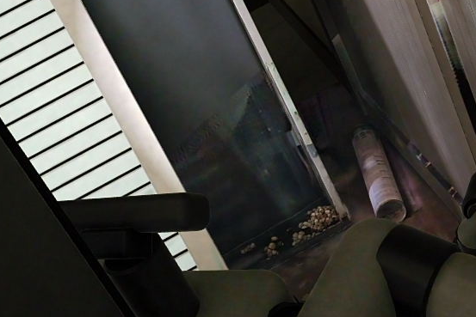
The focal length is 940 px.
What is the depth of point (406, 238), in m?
0.90
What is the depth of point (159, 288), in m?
0.88
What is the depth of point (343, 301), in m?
0.87
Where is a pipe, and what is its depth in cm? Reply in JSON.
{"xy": [361, 135], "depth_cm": 206.9}
